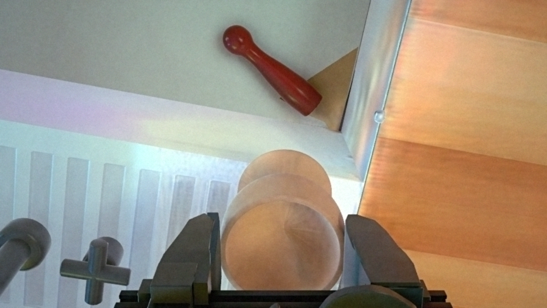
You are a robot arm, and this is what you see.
the dark red bowling pin at (283, 78) camera distance - 36.0cm.
range to point (196, 247) - 18.7cm.
camera range to point (318, 285) - 22.2cm.
